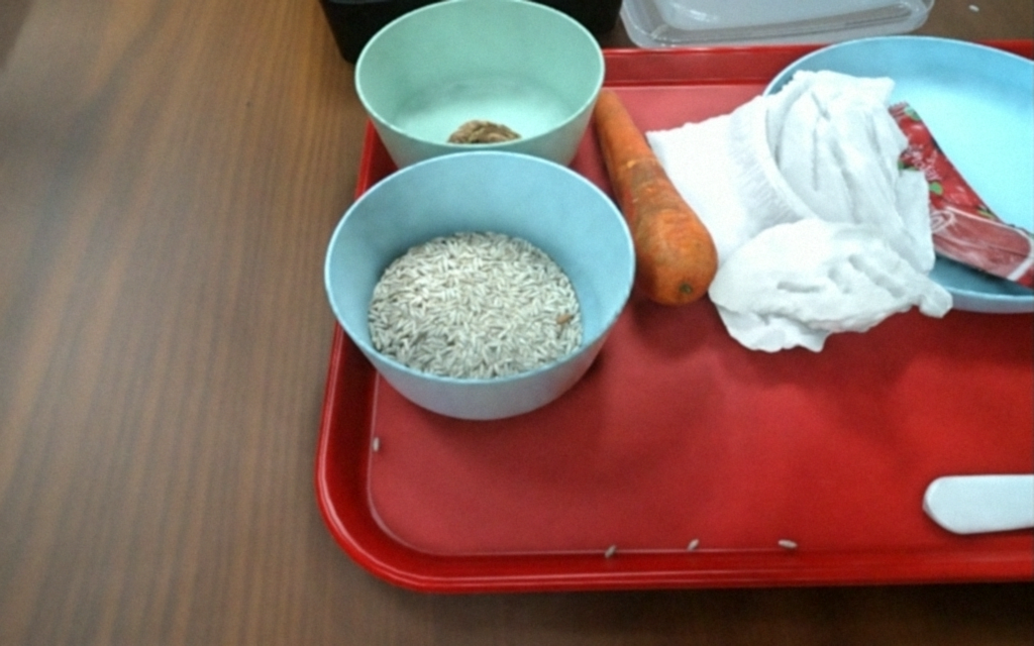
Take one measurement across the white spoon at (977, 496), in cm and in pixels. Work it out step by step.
Physical size ~ 2.1 cm
Edge pixels: (977, 476), (979, 531)
Apparent size = sqrt((979 - 977)**2 + (531 - 476)**2) = 55 px
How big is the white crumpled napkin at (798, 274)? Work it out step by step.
Physical size ~ 8.0 cm
Edge pixels: (718, 271), (930, 280)
Apparent size = sqrt((930 - 718)**2 + (280 - 271)**2) = 212 px
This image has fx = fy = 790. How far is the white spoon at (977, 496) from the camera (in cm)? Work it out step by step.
Distance from the camera = focal length * physical size / apparent size = 790 * 2.1 / 55 = 30.2 cm
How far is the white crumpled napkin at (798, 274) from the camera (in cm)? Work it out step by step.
Distance from the camera = focal length * physical size / apparent size = 790 * 8.0 / 212 = 29.8 cm
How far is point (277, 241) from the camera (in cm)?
38.5
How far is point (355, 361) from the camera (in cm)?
32.5
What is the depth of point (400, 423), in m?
0.32
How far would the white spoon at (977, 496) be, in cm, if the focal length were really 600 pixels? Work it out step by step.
Distance from the camera = focal length * physical size / apparent size = 600 * 2.1 / 55 = 22.9 cm
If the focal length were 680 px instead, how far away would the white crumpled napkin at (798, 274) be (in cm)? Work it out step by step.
Distance from the camera = focal length * physical size / apparent size = 680 * 8.0 / 212 = 25.7 cm
